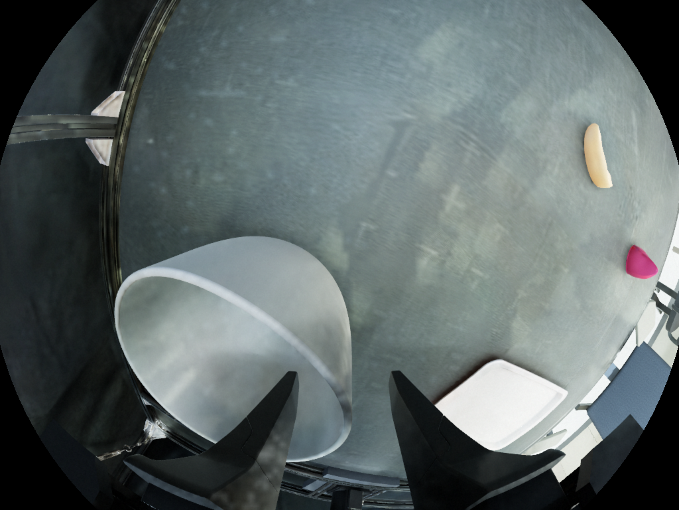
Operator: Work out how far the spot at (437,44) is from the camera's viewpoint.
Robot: 11.6 centimetres.
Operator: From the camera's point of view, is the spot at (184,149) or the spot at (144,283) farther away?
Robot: The spot at (184,149).
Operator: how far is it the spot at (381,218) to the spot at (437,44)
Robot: 13.9 centimetres.
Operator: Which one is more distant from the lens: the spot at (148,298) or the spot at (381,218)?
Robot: The spot at (381,218).
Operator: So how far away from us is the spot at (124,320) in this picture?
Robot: 8.5 centimetres.
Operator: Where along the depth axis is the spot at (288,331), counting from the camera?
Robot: 6.6 centimetres.
